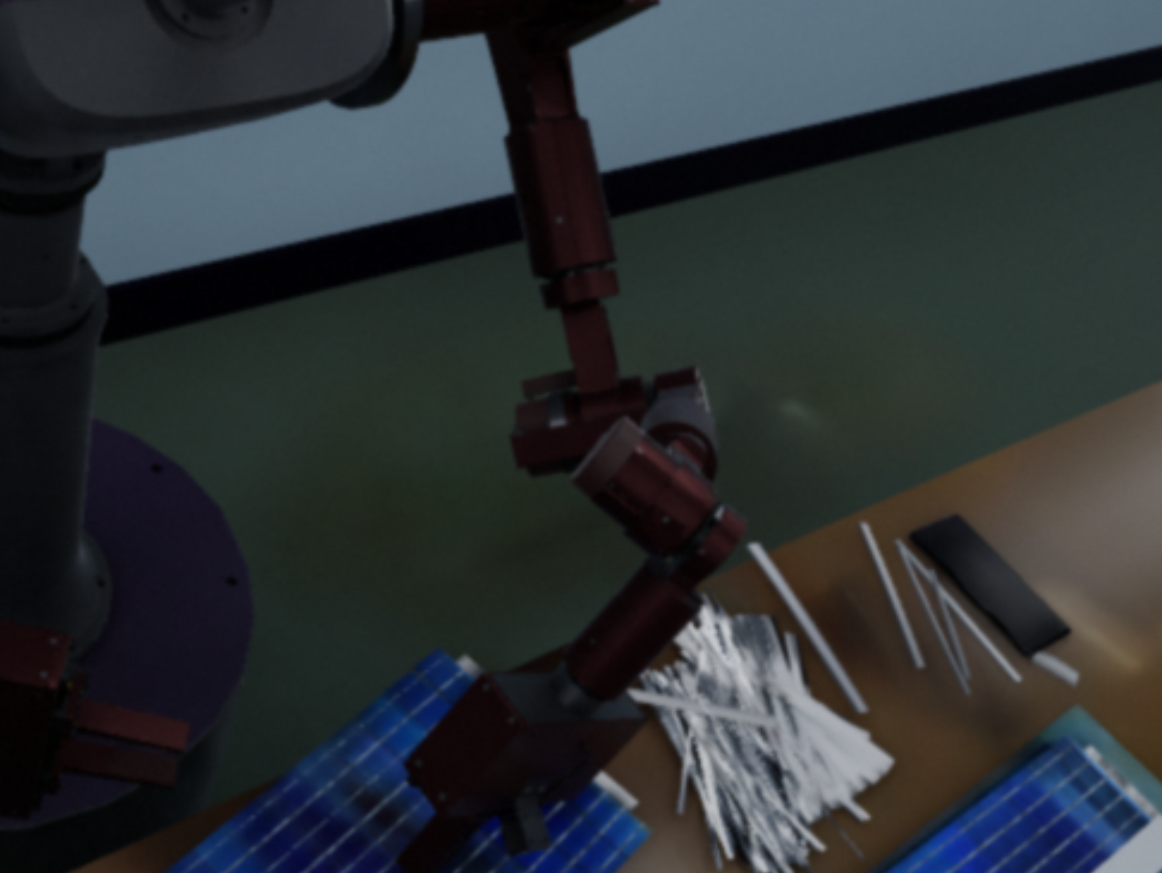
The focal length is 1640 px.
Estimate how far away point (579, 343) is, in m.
1.357
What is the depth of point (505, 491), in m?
2.434
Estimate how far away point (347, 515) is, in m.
2.312
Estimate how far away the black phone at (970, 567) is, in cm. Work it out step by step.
True size: about 15.0 cm
Edges: (927, 524), (1049, 645)
Size in the image = sqrt((1049 - 927)^2 + (645 - 524)^2) = 172 px
Depth = focal length * true size / size in the image = 1640 * 15.0 / 172 = 143.0 cm
